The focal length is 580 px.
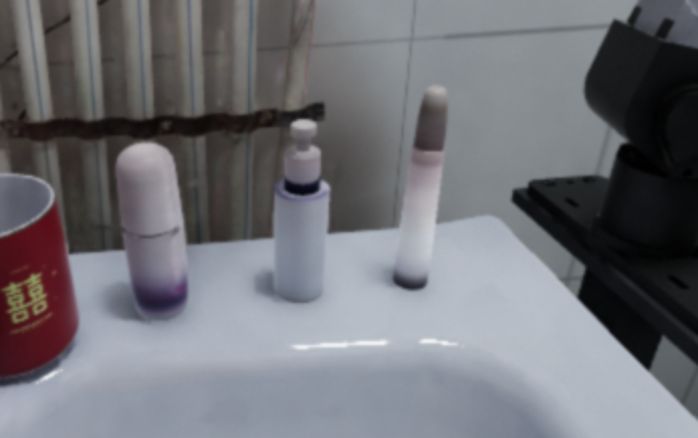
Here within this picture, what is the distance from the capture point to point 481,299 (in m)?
0.431

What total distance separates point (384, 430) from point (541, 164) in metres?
0.465

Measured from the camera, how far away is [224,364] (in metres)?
0.362

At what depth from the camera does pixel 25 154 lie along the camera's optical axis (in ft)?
1.866

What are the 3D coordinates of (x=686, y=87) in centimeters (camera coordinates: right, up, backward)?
(18.5, 7.6, -38.1)

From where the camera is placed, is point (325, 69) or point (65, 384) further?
point (325, 69)

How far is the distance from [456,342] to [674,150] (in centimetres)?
16.9

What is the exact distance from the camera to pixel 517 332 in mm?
405

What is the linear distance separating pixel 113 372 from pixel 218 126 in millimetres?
282

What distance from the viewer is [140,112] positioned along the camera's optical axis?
51.8 cm

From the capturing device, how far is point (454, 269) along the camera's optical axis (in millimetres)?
460

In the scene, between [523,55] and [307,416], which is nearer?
[307,416]

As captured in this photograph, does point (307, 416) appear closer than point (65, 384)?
No

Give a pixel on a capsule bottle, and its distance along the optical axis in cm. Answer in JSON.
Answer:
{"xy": [168, 265], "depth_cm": 35.7}

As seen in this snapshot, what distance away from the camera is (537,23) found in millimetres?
668

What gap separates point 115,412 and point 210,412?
0.061 metres

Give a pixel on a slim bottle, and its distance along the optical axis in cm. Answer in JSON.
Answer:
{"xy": [422, 170], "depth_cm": 38.7}

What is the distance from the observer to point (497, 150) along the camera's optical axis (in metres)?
0.733

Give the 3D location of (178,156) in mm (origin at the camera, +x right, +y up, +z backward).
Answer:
(-195, 70, -621)
